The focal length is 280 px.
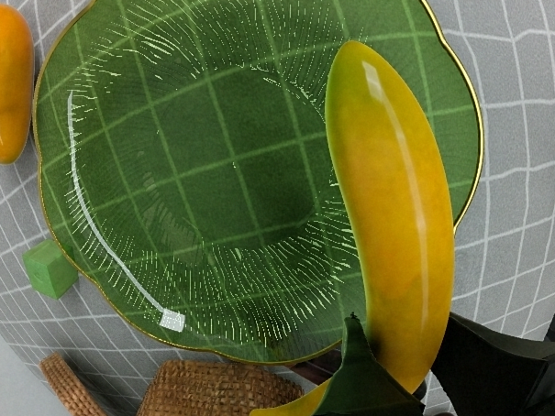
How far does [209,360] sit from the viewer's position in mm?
226

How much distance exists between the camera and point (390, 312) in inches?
3.10

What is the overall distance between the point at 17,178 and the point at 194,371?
0.236m

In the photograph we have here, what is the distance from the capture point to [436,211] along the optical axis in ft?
0.214

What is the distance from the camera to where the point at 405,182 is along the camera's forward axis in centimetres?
6.3

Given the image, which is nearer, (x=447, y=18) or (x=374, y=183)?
(x=374, y=183)

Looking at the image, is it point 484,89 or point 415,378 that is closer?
point 415,378

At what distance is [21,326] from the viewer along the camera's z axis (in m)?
0.256

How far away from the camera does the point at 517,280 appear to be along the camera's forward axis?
175 mm

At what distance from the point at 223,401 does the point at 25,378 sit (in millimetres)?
461

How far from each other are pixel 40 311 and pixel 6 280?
2.52 inches

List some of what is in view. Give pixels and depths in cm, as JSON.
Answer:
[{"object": "yellow banana", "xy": [399, 251], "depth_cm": 6.9}, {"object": "orange yellow mango", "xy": [6, 118], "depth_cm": 11.6}]

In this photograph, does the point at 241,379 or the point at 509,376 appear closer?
the point at 509,376

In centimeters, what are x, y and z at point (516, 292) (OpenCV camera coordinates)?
(21.4, 7.2, 18.0)

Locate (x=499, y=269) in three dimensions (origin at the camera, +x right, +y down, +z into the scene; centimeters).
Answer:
(17.8, 4.6, 17.3)

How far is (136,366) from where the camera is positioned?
0.802 feet

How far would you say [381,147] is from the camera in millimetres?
61

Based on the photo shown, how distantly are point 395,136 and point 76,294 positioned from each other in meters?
0.284
